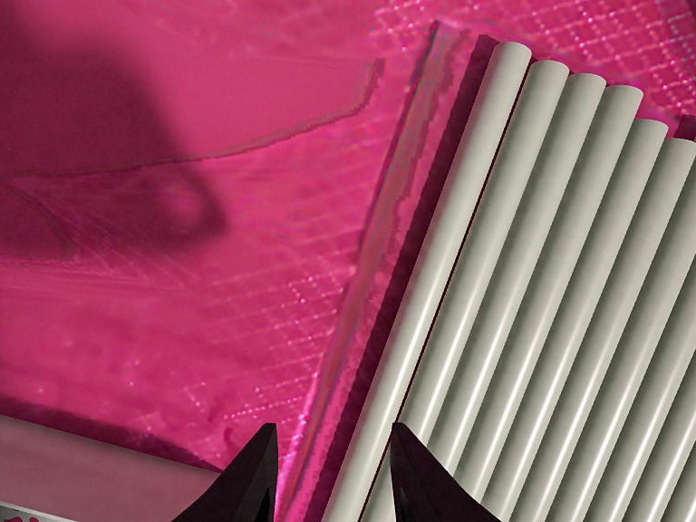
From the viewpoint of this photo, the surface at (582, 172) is 7.7 in away.
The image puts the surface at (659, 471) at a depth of 8.2 in.
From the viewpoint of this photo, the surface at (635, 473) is 8.1 in away.
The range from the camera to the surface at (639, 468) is 8.1 in.
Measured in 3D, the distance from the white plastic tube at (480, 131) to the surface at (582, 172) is 2.1 in.
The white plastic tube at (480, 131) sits 7.4 in from the camera.
